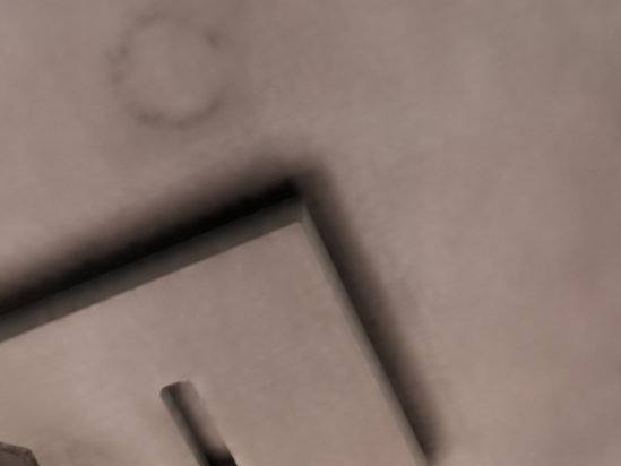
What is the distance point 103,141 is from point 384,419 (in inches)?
2.12

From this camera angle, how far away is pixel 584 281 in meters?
0.193

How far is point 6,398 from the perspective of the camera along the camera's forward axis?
0.189m

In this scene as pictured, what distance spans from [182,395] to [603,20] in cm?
7.7

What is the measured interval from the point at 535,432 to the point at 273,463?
0.040 m

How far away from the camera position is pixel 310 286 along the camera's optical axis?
0.601ft

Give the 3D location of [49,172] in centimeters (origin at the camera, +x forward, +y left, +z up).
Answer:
(18.5, 3.5, 0.8)

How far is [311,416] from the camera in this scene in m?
0.191

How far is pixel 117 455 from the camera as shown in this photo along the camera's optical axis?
19.3 centimetres

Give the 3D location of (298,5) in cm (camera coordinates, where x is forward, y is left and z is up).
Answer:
(17.7, 0.2, 2.9)

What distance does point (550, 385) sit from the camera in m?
0.200

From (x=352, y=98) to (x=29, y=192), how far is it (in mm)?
45

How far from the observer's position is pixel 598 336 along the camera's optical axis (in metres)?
0.197

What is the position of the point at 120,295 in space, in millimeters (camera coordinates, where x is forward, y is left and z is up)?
(183, 25, -8)

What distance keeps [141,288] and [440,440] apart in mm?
52

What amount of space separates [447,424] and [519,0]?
6.4cm

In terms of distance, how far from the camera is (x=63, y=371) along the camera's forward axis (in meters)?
0.188

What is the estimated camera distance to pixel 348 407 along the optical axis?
0.191 m
